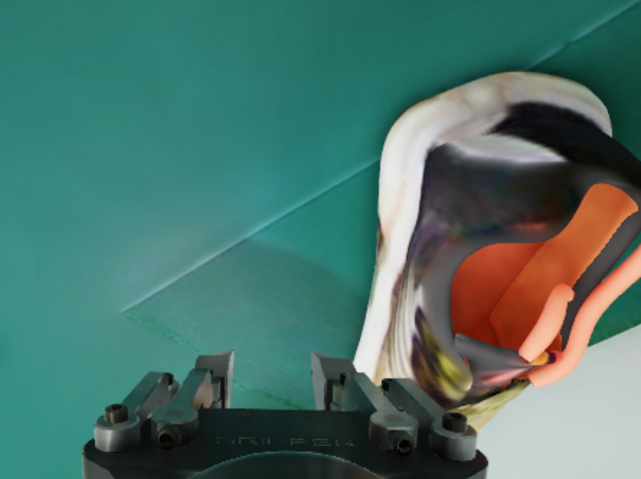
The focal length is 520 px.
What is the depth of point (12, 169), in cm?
27.4
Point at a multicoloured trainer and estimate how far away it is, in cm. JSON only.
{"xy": [496, 275], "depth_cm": 31.1}
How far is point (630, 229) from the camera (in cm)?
25.0
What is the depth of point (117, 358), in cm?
36.5
